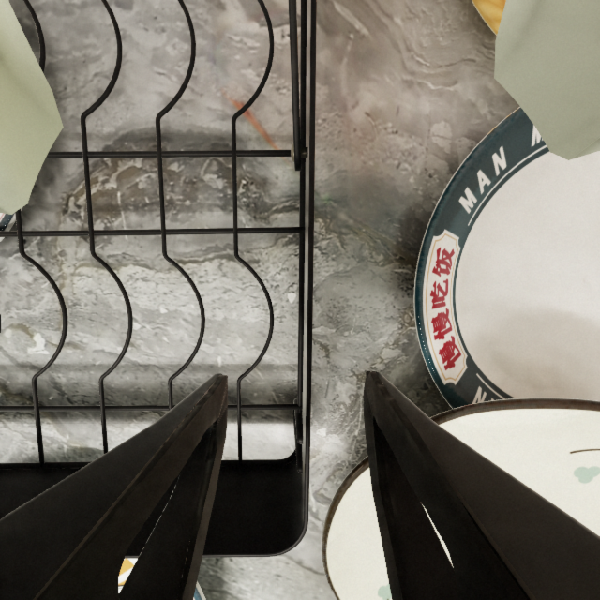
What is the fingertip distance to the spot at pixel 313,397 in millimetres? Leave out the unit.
83
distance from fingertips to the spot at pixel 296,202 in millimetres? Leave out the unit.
106
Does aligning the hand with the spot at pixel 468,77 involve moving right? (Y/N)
Y.
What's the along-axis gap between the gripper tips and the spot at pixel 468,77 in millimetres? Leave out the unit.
118
